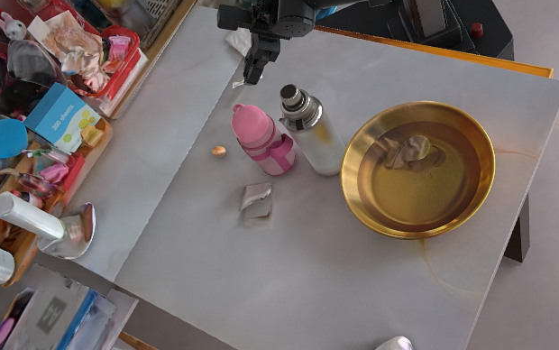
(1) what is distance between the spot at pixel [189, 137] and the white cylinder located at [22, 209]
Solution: 0.43 m
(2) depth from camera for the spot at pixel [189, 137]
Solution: 1.58 m
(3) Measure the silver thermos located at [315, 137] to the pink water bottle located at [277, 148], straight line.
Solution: 0.10 m
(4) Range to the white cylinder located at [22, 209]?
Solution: 1.40 m
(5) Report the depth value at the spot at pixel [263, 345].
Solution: 1.26 m
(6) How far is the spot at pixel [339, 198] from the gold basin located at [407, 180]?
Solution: 0.17 m
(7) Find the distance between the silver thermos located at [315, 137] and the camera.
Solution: 1.24 m
